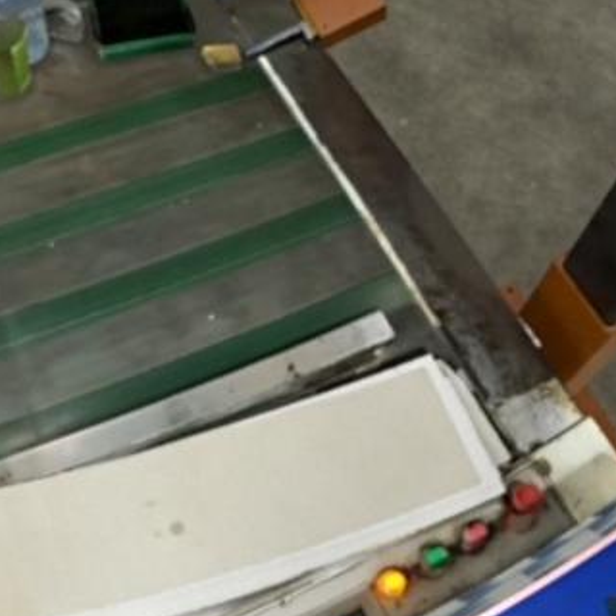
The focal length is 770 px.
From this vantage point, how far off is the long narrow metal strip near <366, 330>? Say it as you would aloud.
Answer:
nine hundred fifty millimetres
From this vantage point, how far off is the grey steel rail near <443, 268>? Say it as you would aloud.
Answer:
one thousand thirty-one millimetres
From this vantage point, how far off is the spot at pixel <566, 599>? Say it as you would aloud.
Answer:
six hundred seventeen millimetres
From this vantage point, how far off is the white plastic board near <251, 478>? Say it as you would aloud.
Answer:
eight hundred forty-two millimetres
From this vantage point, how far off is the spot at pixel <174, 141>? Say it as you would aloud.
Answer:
one thousand ninety-seven millimetres
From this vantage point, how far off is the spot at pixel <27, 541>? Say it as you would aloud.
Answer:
seven hundred seventy-five millimetres
